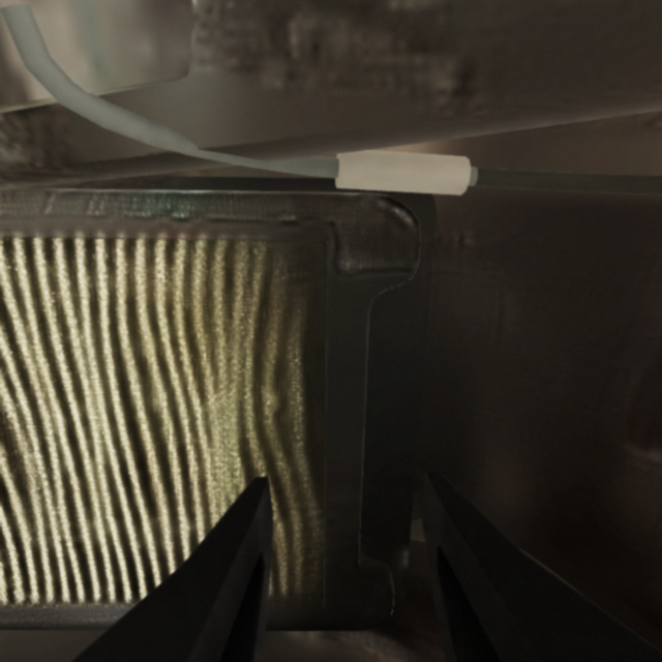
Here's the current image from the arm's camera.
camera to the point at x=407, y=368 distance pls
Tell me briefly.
In camera coordinates, the point at x=407, y=368 has a depth of 12.8cm.
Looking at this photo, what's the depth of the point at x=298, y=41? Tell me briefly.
The point at x=298, y=41 has a depth from the camera of 6.3cm.
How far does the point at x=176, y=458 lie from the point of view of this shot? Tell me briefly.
The z-distance from the camera to the point at x=176, y=458 is 12.6cm.
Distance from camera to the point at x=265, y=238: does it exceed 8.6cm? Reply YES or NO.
YES
